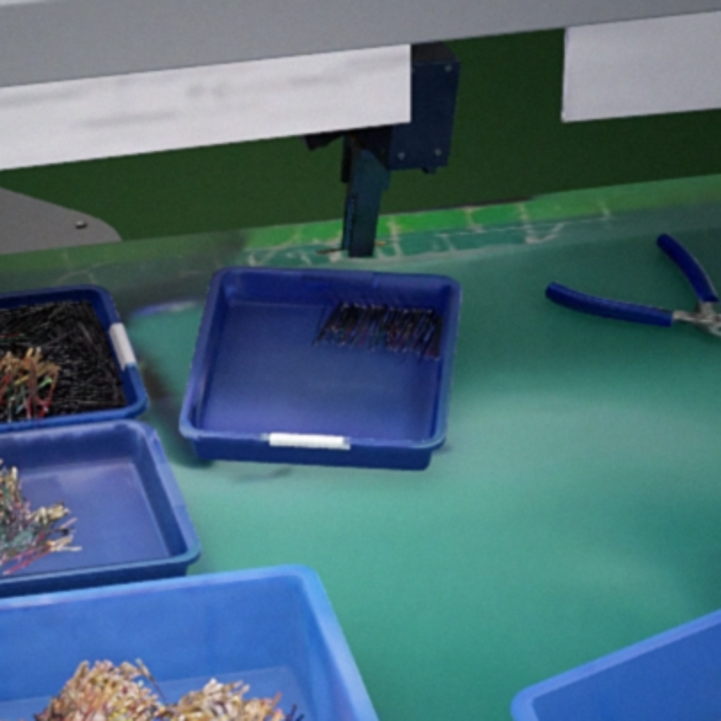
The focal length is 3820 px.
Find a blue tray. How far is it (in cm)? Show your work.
Location: (277, 407)
Endpoints: (191, 360), (452, 374)
Apparent size = √((452 − 191)² + (374 − 360)²) = 261 px
Actual size ≈ 16.9 cm
Distance = focal length × actual size / apparent size = 3820 × 16.9 / 261 = 247.3 cm
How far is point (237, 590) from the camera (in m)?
2.188
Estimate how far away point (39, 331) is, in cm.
250.0
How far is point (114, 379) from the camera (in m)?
2.452
